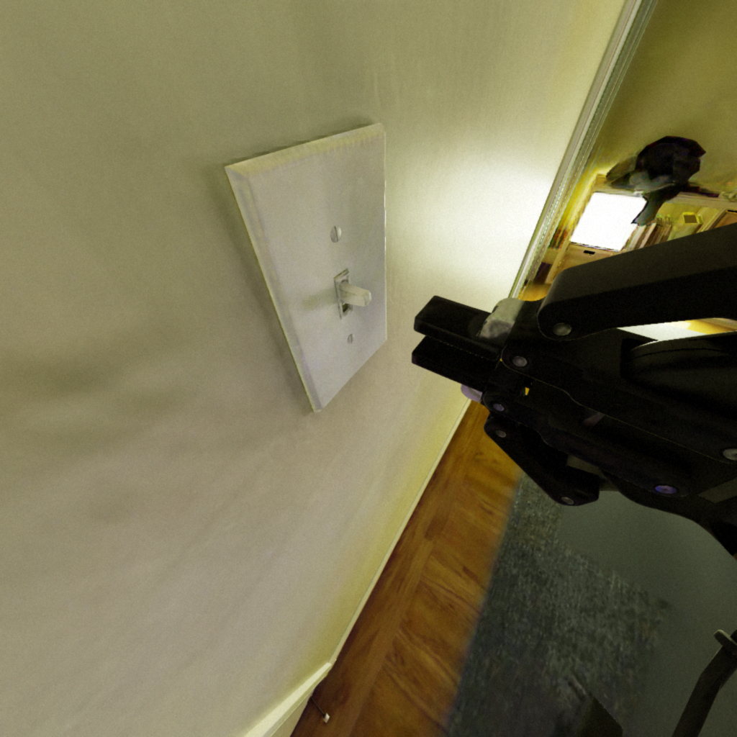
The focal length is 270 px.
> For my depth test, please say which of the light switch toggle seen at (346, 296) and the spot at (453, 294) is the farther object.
The spot at (453, 294)
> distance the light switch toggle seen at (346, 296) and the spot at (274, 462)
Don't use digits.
Ten centimetres
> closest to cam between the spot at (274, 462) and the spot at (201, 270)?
The spot at (201, 270)
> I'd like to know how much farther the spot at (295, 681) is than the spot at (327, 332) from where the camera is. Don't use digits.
Thirty-six centimetres
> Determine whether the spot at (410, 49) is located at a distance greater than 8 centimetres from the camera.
Yes
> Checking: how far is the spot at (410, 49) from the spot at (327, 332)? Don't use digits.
Thirteen centimetres
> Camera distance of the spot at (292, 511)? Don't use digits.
Twenty centimetres
